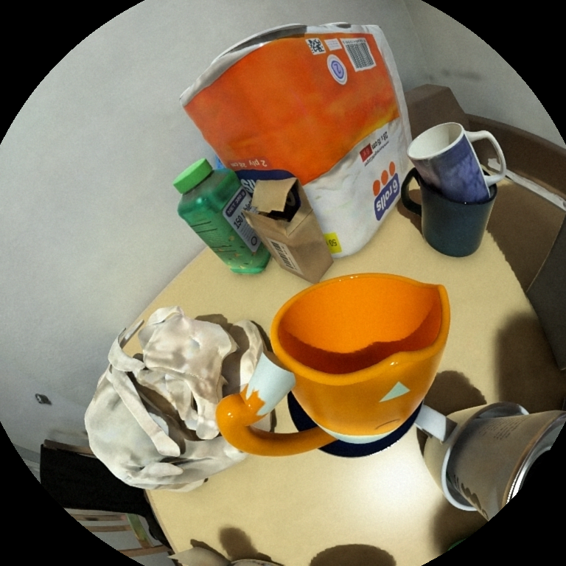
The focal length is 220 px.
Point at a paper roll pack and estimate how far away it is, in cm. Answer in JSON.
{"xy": [284, 89], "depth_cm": 13.4}
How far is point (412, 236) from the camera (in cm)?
26.9
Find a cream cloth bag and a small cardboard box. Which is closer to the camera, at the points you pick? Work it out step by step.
Cream cloth bag: at (185, 390), depth ≈ 20.2 cm
Small cardboard box: at (309, 255), depth ≈ 26.1 cm
Depths: 20.2 < 26.1
Closer: cream cloth bag
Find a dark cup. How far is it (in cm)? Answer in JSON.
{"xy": [441, 227], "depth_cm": 20.2}
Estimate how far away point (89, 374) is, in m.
0.470
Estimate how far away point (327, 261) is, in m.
0.294
